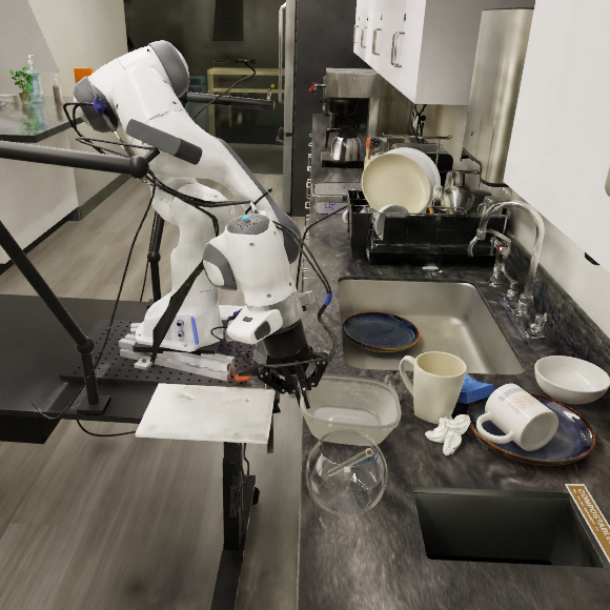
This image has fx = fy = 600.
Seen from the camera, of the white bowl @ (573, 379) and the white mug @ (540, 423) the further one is the white bowl.
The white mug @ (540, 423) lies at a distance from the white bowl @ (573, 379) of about 0.28 meters.
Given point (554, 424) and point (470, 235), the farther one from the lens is point (470, 235).
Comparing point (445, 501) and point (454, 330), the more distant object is point (454, 330).
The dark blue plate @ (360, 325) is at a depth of 1.76 meters.
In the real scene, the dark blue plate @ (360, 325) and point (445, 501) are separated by 0.83 meters, point to point.
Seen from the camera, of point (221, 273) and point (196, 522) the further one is point (196, 522).
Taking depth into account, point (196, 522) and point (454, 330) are 1.07 meters apart.
